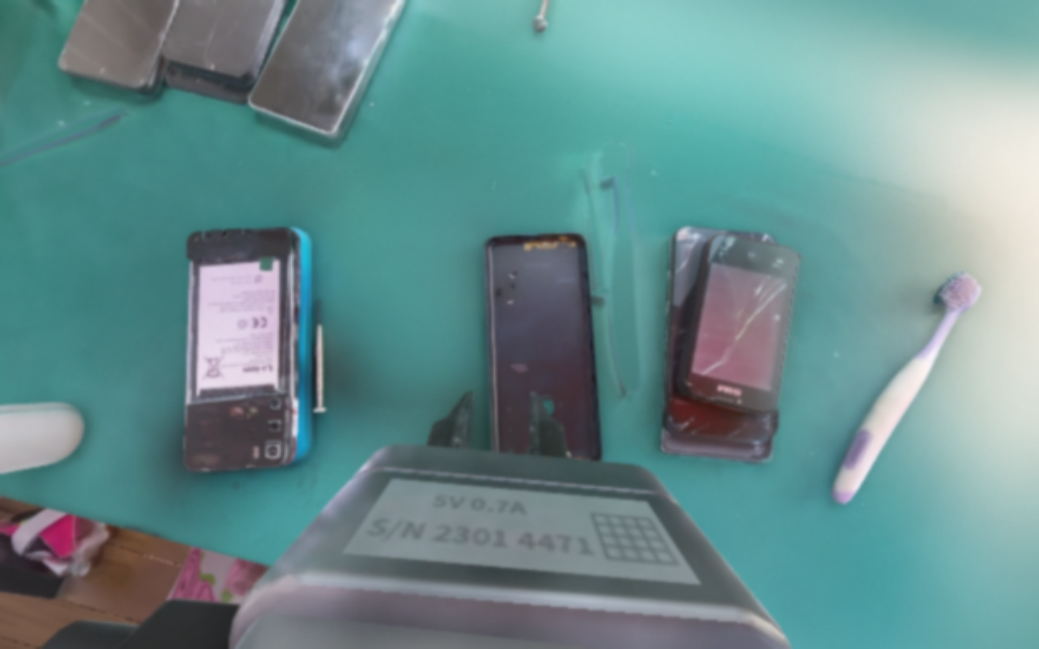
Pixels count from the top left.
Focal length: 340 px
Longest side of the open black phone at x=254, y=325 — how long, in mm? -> 143
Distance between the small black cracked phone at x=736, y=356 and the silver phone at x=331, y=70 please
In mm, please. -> 367
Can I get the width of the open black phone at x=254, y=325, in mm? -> 76
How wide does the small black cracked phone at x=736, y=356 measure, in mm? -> 64
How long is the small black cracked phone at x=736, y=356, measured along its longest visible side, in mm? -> 116
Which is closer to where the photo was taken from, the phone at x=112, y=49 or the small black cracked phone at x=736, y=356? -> small black cracked phone
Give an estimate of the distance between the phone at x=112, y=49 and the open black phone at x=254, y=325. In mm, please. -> 261
